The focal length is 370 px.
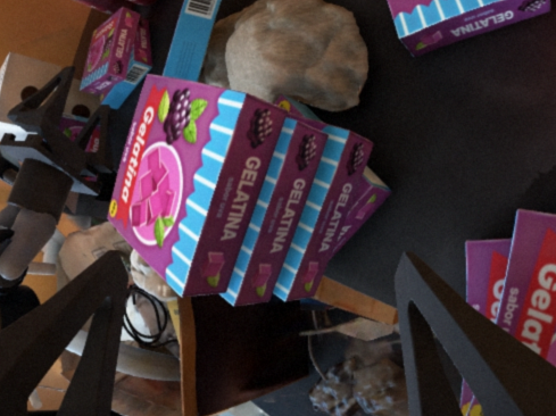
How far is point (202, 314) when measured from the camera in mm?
497

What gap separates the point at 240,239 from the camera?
16.5cm

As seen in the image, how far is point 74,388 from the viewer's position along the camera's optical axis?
9.2cm

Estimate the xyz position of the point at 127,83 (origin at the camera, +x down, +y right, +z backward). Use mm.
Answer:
(-148, -180, -406)

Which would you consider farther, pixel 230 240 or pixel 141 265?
pixel 141 265

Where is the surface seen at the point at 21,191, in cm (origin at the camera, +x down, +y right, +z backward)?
(-1.2, -22.9, -28.0)

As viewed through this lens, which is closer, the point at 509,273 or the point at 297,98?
the point at 509,273

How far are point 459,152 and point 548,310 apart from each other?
10.0cm

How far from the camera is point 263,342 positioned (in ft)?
1.908

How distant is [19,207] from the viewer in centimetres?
28.8

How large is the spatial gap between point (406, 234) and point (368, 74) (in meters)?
0.101

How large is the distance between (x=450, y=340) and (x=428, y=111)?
150 mm

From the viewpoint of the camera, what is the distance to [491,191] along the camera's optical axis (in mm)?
168

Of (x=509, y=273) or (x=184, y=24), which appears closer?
(x=509, y=273)

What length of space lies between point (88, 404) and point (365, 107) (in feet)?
0.679

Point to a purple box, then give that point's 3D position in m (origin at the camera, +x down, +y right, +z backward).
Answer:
(312,249), at (0.020, 0.016, -0.179)

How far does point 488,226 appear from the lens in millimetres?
168

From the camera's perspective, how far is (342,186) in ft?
0.585
